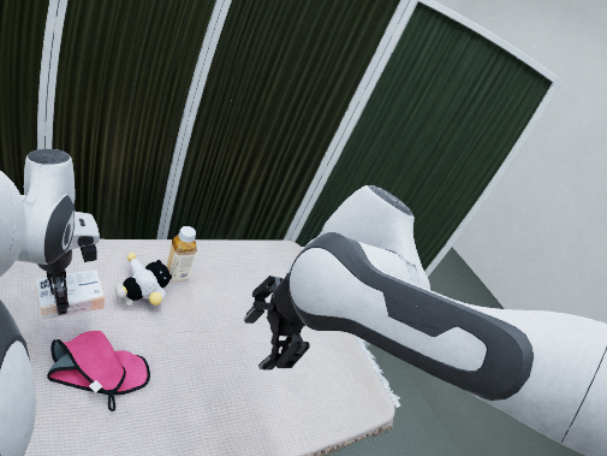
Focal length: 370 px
distance the spot at <393, 41> and the pink cloth at <75, 369>
No need to be exact. Answer: 129 cm
distance camera the pink cloth at <75, 369>
No need to be exact. Answer: 66 cm
Taking depth into account, what's the distance between the spot at <178, 134> and the spot at <45, 373>? No need to be exact. Answer: 96 cm
the camera and the spot at <178, 134> more than 60 cm apart? Answer: yes
The spot at <393, 41>: less than 50 cm from camera? Answer: no
